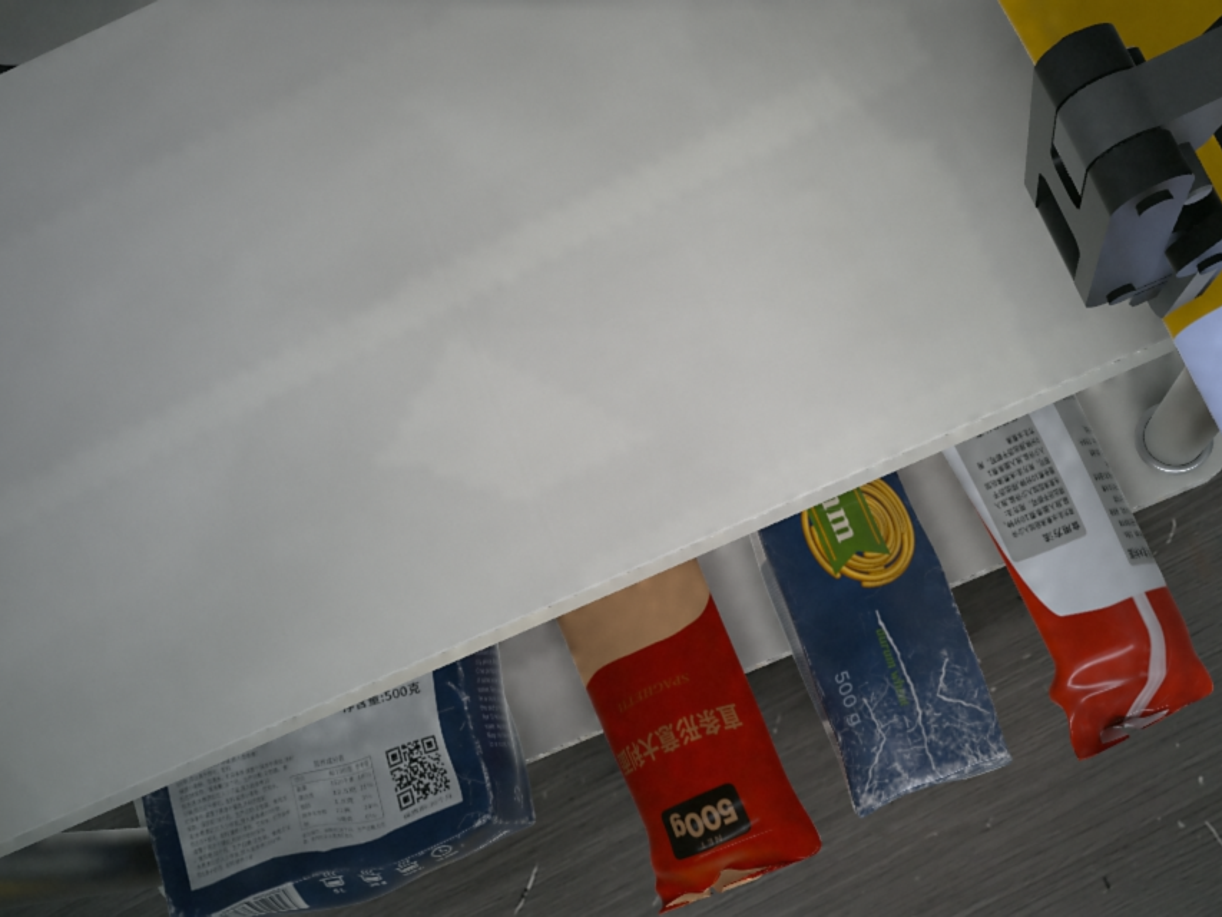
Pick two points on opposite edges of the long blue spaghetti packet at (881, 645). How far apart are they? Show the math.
Real size ≈ 7.0 cm
Edge pixels: (802, 677), (959, 614)
Apparent size = sqrt((959 - 802)^2 + (677 - 614)^2) = 169 px
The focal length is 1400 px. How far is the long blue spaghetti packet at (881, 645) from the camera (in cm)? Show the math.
Depth = focal length * real size / apparent size = 1400 * 7.0 / 169 = 58.0 cm
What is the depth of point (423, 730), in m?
0.545
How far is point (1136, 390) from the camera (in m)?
0.594
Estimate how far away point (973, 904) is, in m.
0.622
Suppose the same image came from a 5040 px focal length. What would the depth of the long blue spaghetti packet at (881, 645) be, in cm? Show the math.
Depth = focal length * real size / apparent size = 5040 * 7.0 / 169 = 208.8 cm
